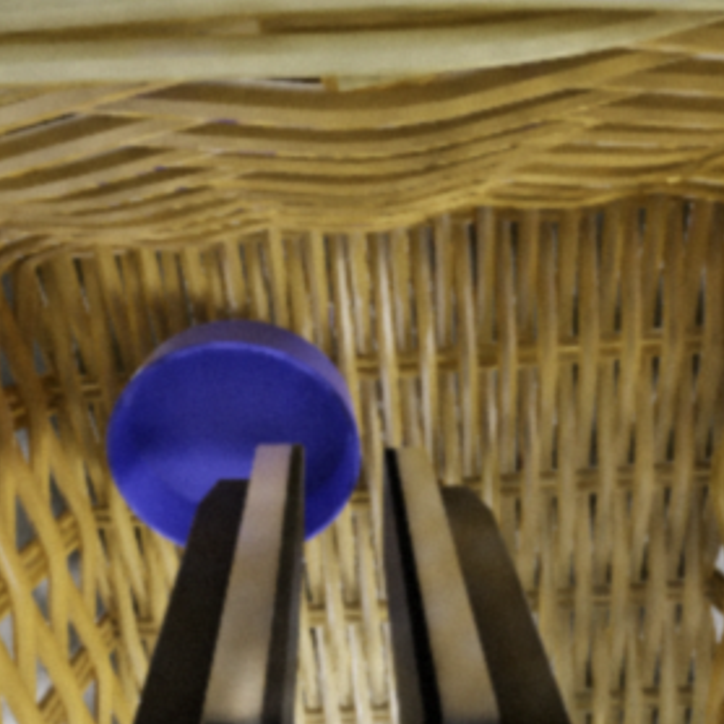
Prompt: Let me know the depth of point (527,282).
Response: roughly 10.3 cm

Prompt: Say the depth of the wicker basket at pixel (488,123).
Response: roughly 4.6 cm

Prompt: For this image, determine the depth of point (45,201).
Response: roughly 6.0 cm

